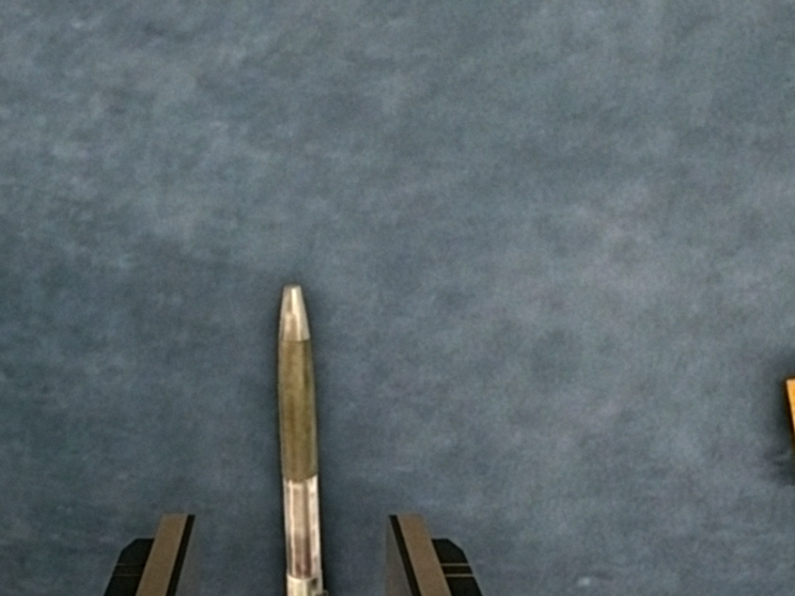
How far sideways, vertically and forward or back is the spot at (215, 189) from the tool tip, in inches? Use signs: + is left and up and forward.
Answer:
[0.8, 2.7, 3.3]
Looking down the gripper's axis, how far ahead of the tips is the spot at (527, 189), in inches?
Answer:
3.3
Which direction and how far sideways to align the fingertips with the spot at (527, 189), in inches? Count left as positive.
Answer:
-2.6
